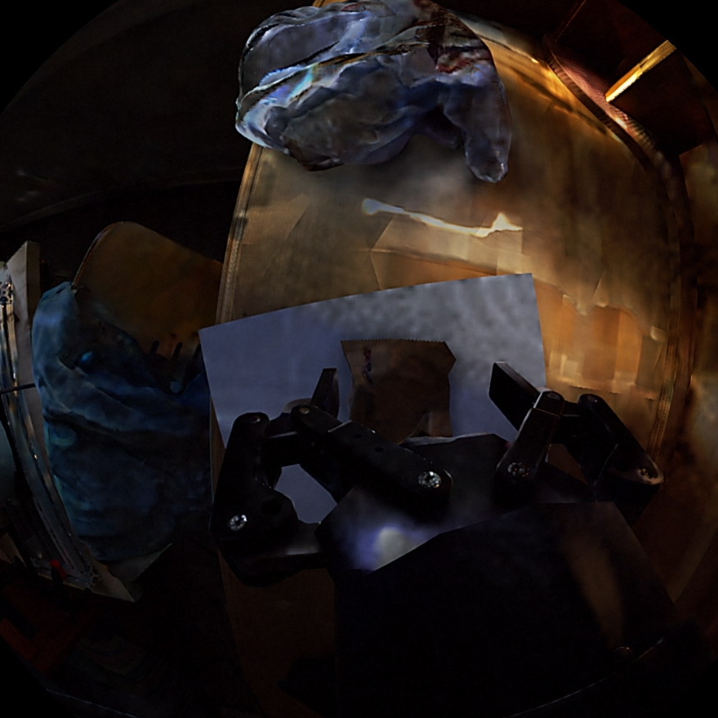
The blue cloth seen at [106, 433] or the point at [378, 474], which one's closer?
The point at [378, 474]
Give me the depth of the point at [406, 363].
0.209 m
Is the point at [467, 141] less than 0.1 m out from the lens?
No
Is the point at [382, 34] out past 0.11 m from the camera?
Yes
